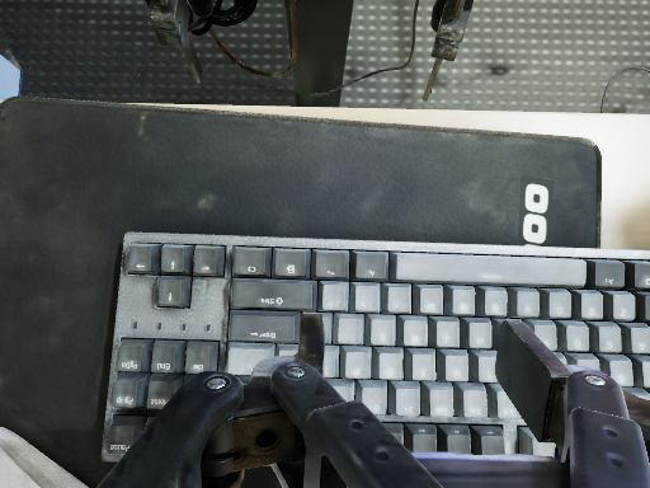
> whether the surface at <497, 271> is farther from the viewer than the surface at <616, 475>
Answer yes or no.
Yes.
> What's the camera's distance to the surface at <158, 357> (millimeters)? Leave out the unit.
273
> Camera distance of the surface at <211, 388> (millimeters)? Leave out the unit.
110
> Now find how far the surface at <158, 357> is from the surface at <497, 271>. Answer in millimeters. Leave out the unit.
202
> For the log: distance between the surface at <211, 388> and the surface at <136, 408> (millimeters)? Leave out the unit.
197
> how far apart the surface at <616, 475> and the surface at <135, 284>
Answer in millimeters. Leave out the unit.
265
> Tell me the distance from the camera to the surface at <135, 284>. Answer in millimeters. Leave out the unit.
289
